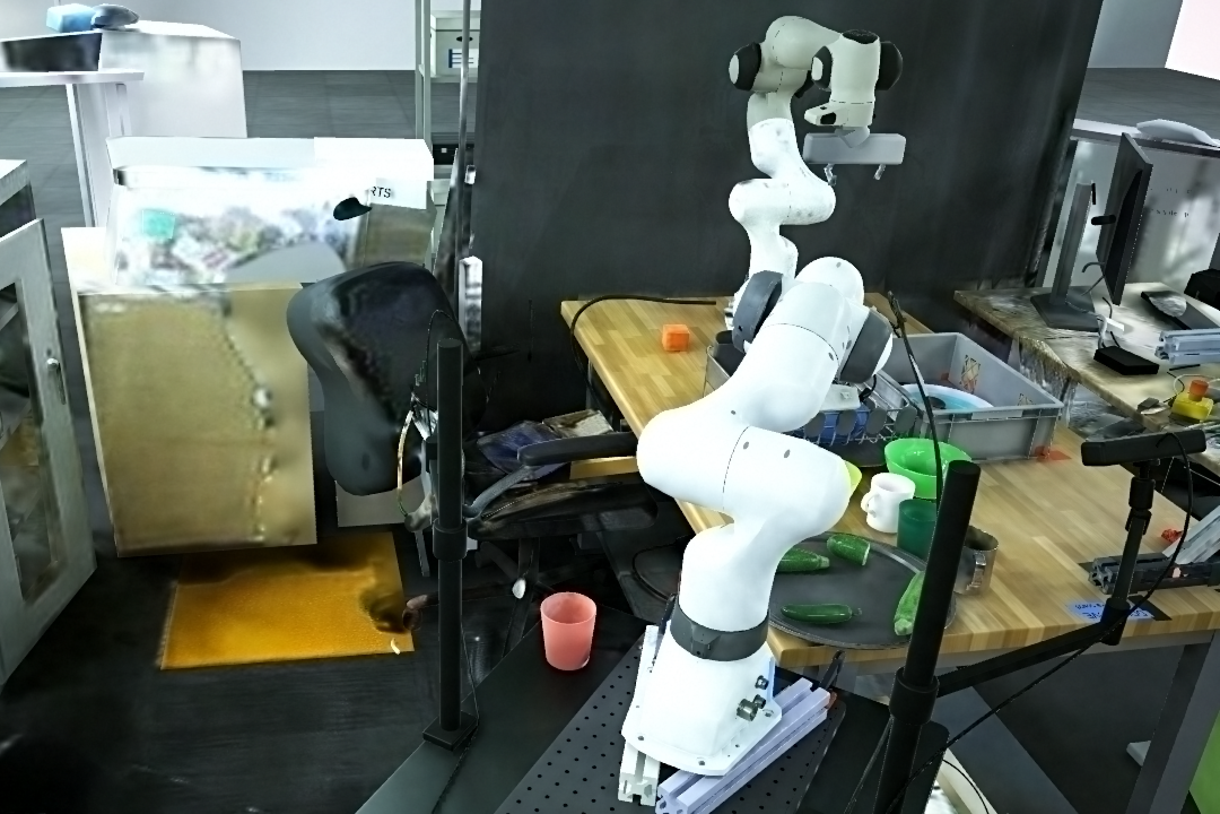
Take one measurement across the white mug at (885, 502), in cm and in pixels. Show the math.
Physical size ≈ 10.5 cm
Endpoints: (874, 527), (898, 475)
Size in pixels = sqrt((898 - 874)^2 + (527 - 475)^2) = 57 px
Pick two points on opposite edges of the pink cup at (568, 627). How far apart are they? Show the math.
Physical size ≈ 11.1 cm
Endpoints: (568, 592), (568, 670)
Size in pixels = 670 - 592 = 78 px
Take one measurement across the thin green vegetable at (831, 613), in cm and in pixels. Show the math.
Physical size ≈ 12.3 cm
Endpoints: (781, 613), (861, 613)
Size in pixels = 861 - 781 = 80 px
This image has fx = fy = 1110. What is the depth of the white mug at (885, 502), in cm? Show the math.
Distance from the camera = focal length * physical size / size in pixels = 1110 * 10.5 / 57 = 204.5 cm
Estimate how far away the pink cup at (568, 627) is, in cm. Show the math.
Distance from the camera = focal length * physical size / size in pixels = 1110 * 11.1 / 78 = 158.0 cm
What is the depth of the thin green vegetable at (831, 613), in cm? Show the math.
Distance from the camera = focal length * physical size / size in pixels = 1110 * 12.3 / 80 = 170.7 cm
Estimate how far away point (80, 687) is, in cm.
268.6
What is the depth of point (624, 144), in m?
2.897
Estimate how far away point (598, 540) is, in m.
3.276
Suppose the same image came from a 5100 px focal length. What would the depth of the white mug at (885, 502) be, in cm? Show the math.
Distance from the camera = focal length * physical size / size in pixels = 5100 * 10.5 / 57 = 939.5 cm
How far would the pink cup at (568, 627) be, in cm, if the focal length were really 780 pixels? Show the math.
Distance from the camera = focal length * physical size / size in pixels = 780 * 11.1 / 78 = 111.0 cm
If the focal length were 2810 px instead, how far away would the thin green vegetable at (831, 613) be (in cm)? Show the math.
Distance from the camera = focal length * physical size / size in pixels = 2810 * 12.3 / 80 = 432.0 cm
